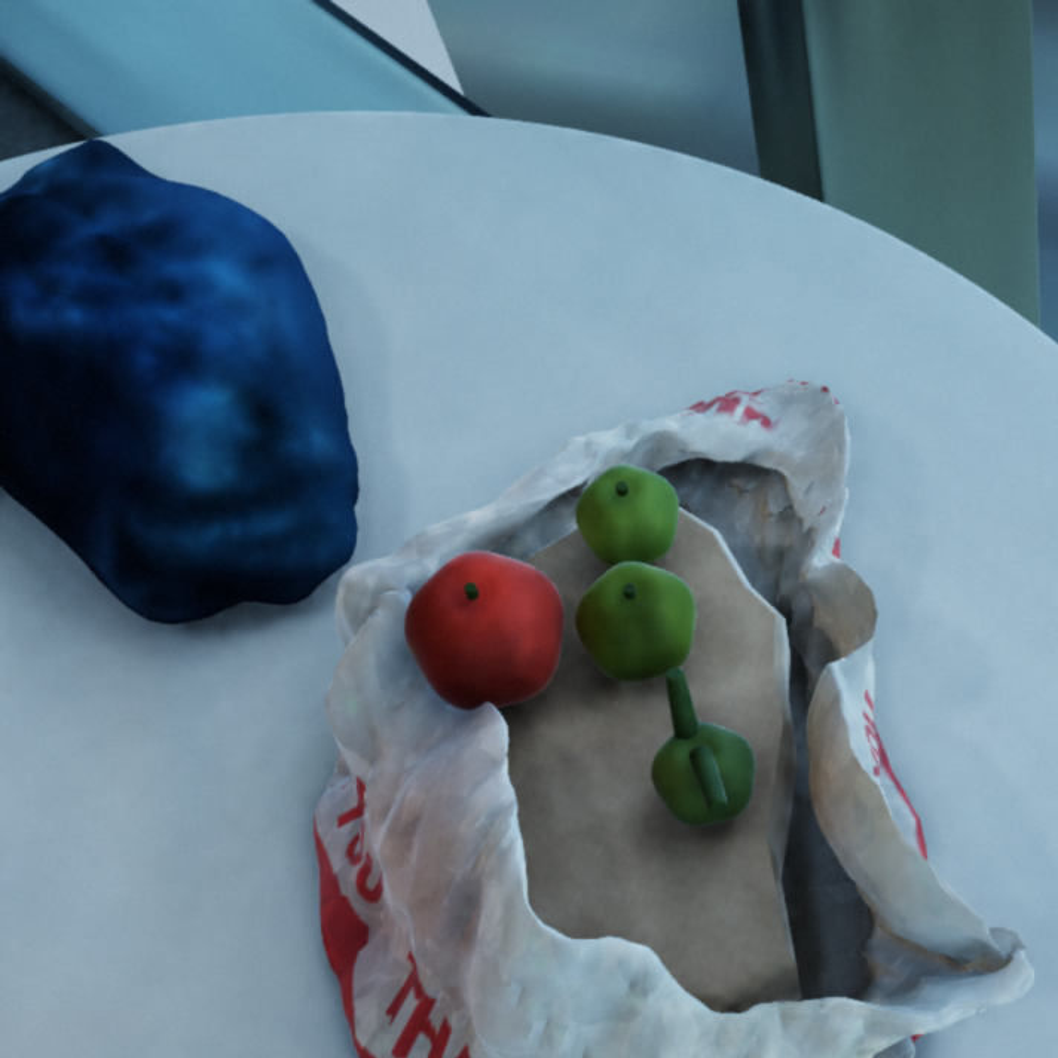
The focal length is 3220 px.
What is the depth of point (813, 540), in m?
1.411
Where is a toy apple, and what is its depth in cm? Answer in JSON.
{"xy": [624, 644], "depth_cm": 131.3}
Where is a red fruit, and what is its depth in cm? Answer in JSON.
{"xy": [508, 623], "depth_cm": 130.1}
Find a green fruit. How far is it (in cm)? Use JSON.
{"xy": [641, 534], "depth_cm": 135.1}
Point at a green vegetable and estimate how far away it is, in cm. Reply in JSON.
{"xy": [711, 792], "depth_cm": 125.8}
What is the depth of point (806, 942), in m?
1.343
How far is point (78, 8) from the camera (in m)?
2.737
